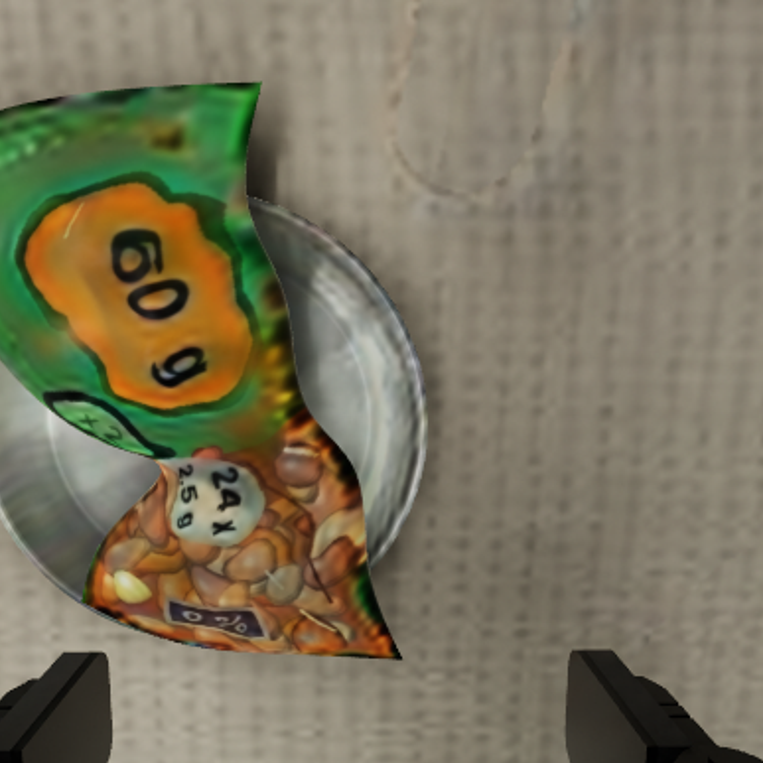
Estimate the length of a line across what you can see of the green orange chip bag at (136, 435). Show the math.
Physical size: about 16.0 cm
Edge pixels: (54, 98), (188, 644)
Size in pixels = sqrt((188 - 54)^2 + (644 - 98)^2) = 562 px
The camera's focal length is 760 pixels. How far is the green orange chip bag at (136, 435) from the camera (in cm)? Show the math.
Distance from the camera = focal length * physical size / size in pixels = 760 * 16.0 / 562 = 21.6 cm
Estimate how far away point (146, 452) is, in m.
0.222
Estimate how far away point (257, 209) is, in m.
0.230
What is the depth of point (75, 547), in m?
0.257
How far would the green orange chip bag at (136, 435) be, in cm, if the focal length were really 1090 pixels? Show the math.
Distance from the camera = focal length * physical size / size in pixels = 1090 * 16.0 / 562 = 31.0 cm
